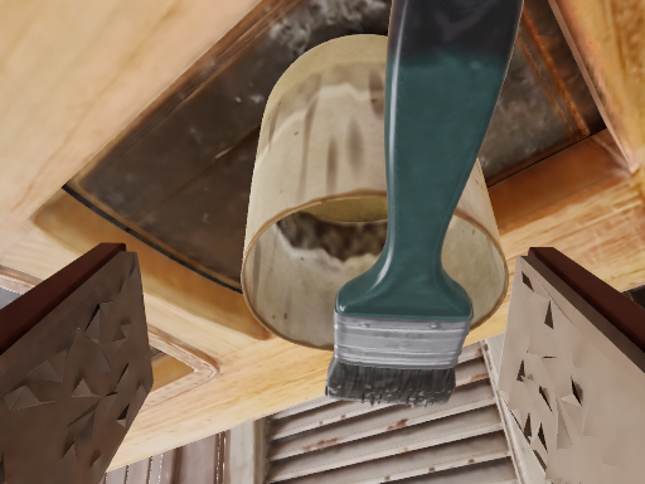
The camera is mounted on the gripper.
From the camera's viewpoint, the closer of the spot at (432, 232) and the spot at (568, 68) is the spot at (432, 232).
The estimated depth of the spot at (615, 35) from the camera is 178 millimetres.
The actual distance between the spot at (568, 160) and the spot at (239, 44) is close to 179 millimetres.
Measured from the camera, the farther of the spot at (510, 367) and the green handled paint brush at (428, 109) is the green handled paint brush at (428, 109).
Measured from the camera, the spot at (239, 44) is 228 millimetres away.
